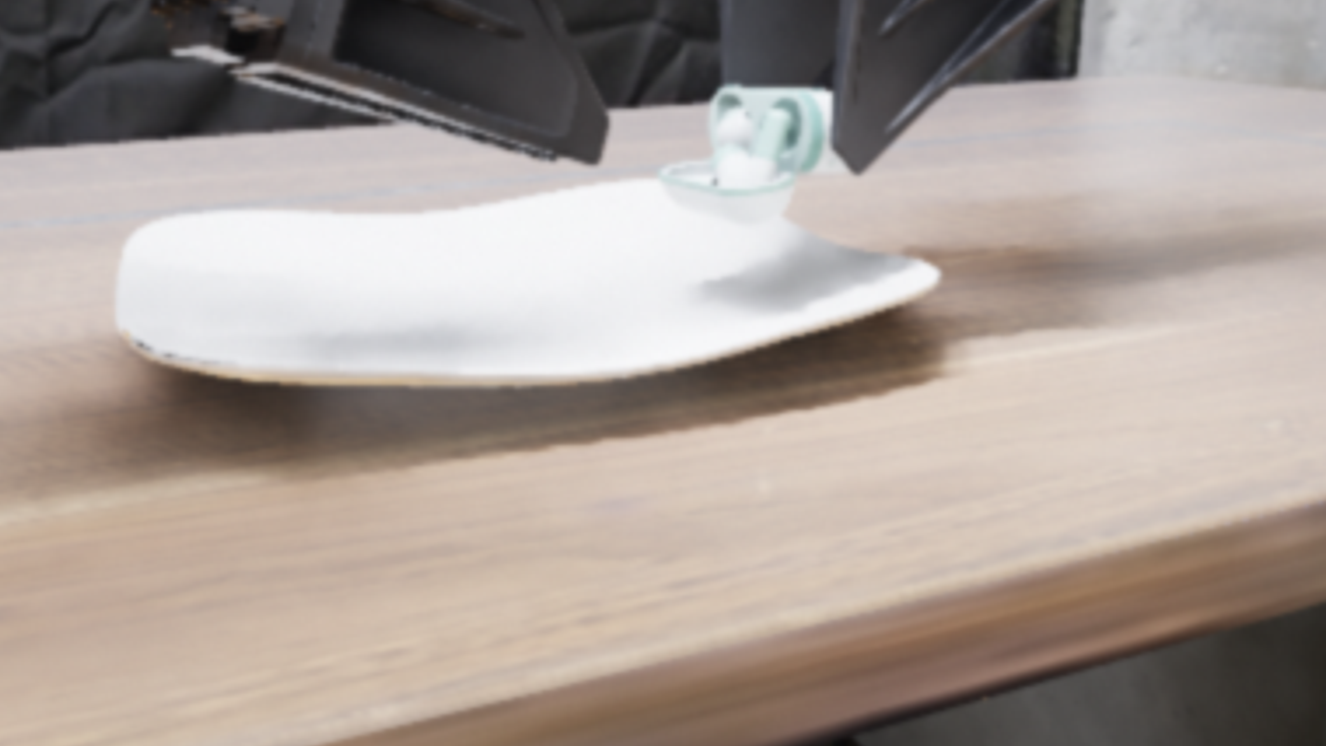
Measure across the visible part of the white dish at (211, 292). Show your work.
Physical span ≈ 22.0 cm
Opposite edges: (115, 318), (906, 258)
Span in the image = √((906 - 115)² + (318 - 258)²) = 793 px
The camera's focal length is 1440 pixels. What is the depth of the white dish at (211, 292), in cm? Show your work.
Depth = focal length × physical span / span in the image = 1440 × 22.0 / 793 = 39.9 cm
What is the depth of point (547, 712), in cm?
22.5
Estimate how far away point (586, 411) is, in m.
0.355
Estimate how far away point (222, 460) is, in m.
0.325
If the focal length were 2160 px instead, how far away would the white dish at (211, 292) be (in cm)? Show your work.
Depth = focal length × physical span / span in the image = 2160 × 22.0 / 793 = 59.9 cm
